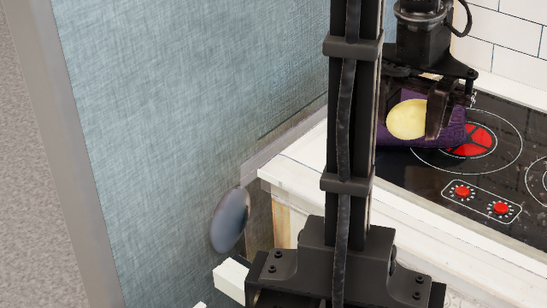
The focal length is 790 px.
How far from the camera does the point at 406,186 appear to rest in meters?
0.713

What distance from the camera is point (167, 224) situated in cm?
80.6

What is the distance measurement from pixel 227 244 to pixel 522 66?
1.200 feet

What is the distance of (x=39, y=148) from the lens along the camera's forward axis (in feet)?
6.244

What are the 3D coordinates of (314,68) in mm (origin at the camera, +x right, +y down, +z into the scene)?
(47, -98, 909)

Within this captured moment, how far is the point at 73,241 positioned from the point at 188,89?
18.3 cm

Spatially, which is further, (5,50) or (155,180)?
(5,50)

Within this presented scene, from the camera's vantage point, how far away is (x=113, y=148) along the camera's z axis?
70.6 centimetres

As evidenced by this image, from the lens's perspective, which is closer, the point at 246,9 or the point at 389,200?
the point at 389,200

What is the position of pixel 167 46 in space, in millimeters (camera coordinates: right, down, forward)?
(-95, -96, 712)

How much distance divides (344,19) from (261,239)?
653 mm

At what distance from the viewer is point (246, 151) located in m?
0.865

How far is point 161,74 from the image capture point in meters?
0.720

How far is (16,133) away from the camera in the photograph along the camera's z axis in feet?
6.433

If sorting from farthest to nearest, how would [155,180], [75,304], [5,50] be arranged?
[5,50]
[75,304]
[155,180]

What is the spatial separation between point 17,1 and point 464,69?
345mm

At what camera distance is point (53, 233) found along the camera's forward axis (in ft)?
5.432
